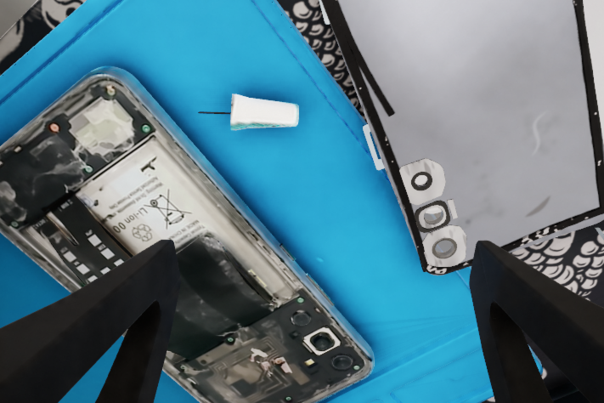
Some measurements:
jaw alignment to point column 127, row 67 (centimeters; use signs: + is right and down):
(-7, -3)
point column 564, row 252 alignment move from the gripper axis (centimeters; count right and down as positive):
(+10, +5)
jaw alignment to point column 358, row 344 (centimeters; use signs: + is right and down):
(+1, +9)
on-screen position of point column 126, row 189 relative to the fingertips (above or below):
above
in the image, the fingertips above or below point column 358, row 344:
above
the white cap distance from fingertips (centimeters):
6
